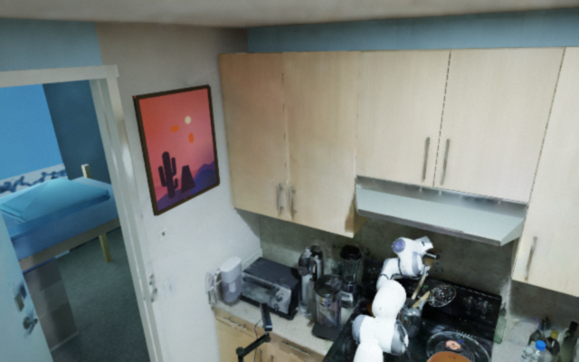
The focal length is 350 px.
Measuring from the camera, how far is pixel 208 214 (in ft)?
7.385

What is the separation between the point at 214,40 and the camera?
6.727 feet

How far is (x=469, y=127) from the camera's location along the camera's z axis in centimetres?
150.7

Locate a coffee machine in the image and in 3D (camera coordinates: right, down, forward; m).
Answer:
(329,328), at (0.242, 0.883, 2.123)

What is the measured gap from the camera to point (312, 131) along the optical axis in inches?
75.46

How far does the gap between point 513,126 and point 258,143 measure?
1.305 metres

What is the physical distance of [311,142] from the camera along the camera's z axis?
1941mm

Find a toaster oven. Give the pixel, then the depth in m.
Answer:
(262, 283), 2.271 m

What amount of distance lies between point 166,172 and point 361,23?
131.0 cm

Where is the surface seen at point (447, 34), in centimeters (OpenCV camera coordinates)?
(75.9, -70.2, 169.9)

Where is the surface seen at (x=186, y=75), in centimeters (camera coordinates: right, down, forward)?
(-55.7, -57.2, 191.8)

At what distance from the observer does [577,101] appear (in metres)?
1.291

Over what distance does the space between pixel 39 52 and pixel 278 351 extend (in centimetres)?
199.4

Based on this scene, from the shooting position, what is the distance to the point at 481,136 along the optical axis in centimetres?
149.2

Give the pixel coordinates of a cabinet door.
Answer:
[409,82]

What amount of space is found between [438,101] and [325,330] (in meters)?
1.427

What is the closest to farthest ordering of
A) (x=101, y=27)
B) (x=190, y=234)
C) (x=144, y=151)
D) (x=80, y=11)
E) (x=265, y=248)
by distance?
(x=80, y=11)
(x=101, y=27)
(x=144, y=151)
(x=190, y=234)
(x=265, y=248)

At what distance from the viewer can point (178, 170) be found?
1.964 m

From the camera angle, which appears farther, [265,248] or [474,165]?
[265,248]

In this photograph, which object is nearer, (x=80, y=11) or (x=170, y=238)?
(x=80, y=11)
